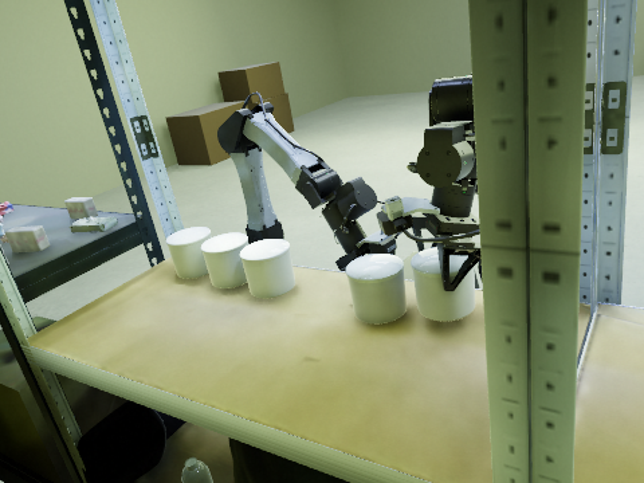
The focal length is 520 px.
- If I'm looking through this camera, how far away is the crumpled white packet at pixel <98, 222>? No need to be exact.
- 114 centimetres
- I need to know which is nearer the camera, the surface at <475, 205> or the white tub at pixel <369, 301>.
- The white tub at pixel <369, 301>
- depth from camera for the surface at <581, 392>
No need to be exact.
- 60 centimetres
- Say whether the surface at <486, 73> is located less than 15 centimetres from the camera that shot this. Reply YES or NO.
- NO
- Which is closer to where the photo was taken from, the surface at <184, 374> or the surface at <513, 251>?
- The surface at <513, 251>
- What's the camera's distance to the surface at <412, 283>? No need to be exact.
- 92 centimetres
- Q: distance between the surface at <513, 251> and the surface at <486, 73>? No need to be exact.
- 13 centimetres
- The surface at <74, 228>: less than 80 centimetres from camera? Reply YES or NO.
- NO
